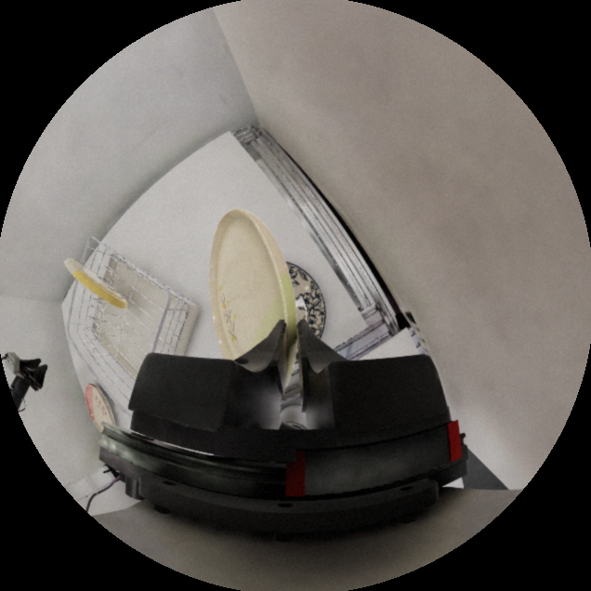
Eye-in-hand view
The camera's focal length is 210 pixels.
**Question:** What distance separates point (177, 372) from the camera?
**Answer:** 31 millimetres.

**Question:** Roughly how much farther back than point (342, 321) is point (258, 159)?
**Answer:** 230 millimetres.

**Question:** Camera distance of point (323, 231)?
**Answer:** 457 millimetres.

